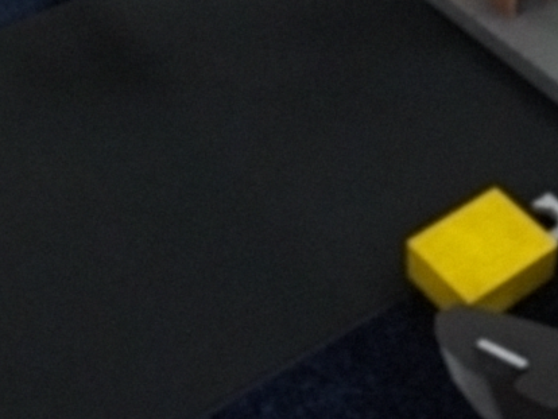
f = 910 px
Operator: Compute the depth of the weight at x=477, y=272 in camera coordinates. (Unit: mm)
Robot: About 326 mm.
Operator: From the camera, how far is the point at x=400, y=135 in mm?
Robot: About 419 mm.
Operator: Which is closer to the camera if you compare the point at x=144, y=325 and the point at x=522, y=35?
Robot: The point at x=144, y=325.
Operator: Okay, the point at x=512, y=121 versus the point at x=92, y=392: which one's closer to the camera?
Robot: The point at x=92, y=392.
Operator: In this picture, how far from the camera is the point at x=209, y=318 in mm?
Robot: About 360 mm.
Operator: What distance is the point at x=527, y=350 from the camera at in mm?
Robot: About 256 mm.
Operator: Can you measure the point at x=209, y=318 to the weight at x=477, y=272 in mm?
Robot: About 105 mm.
